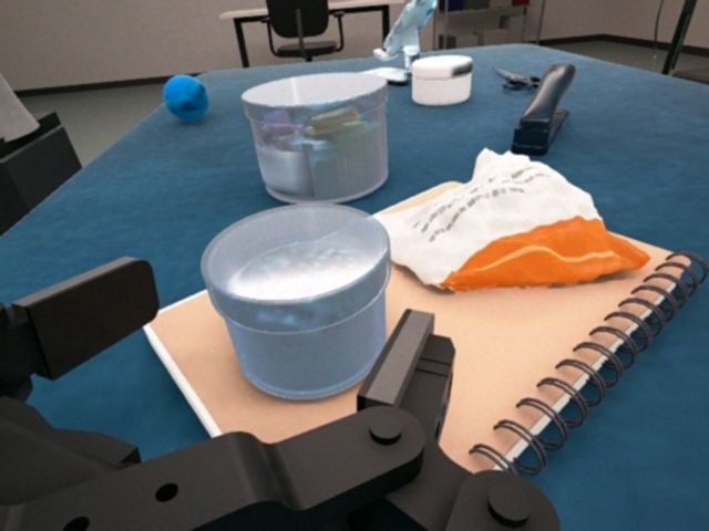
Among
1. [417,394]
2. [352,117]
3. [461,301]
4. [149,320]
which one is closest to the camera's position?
[417,394]

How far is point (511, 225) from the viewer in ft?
0.593

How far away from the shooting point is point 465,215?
184 mm

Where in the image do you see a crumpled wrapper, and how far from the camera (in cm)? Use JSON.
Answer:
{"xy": [495, 238], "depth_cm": 17.7}

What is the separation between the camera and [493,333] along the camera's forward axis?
0.527ft

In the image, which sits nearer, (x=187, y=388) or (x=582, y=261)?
(x=187, y=388)

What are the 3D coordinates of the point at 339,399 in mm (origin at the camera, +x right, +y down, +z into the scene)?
(-5, 45, 140)

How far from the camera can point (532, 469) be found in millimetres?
123

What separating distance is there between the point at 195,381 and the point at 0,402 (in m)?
0.081

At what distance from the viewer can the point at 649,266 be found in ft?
0.618

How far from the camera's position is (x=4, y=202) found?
462 mm

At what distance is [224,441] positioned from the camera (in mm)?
55

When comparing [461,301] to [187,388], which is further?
[461,301]

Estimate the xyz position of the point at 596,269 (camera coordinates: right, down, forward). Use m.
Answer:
(0.104, 0.002, 0.180)

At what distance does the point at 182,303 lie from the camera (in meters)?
0.190

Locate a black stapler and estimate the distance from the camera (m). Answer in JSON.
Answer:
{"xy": [557, 77], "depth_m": 0.362}

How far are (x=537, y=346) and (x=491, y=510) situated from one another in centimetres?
11.4

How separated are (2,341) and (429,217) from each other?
0.156 meters

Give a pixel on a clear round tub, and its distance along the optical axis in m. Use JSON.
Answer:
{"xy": [289, 165], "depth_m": 0.277}

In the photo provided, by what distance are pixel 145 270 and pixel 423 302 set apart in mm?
108
